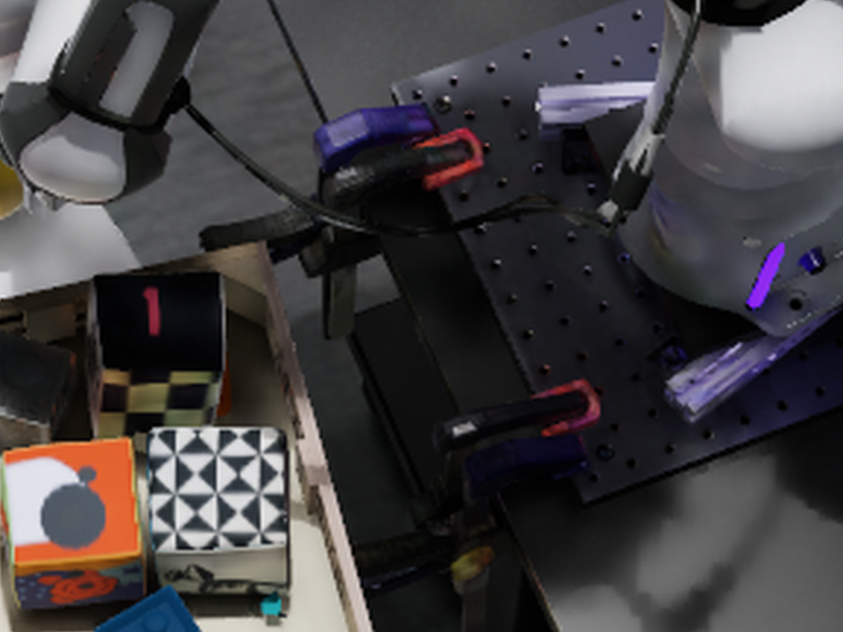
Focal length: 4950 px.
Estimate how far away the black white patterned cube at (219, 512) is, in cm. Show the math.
True span ~ 10.1 cm
Edge pixels: (219, 427), (219, 591)
Span in the image = 591 - 427 = 164 px
Distance from the camera = focal length * true span / span in the image = 4950 * 10.1 / 164 = 304.8 cm
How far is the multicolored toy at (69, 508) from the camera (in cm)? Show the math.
True span ~ 10.3 cm
Edge pixels: (63, 442), (80, 605)
Span in the image = sqrt((80 - 63)**2 + (605 - 442)**2) = 164 px
Distance from the camera = focal length * true span / span in the image = 4950 * 10.3 / 164 = 310.9 cm
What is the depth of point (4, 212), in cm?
310.6
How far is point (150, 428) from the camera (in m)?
3.041
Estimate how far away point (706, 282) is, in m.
3.019
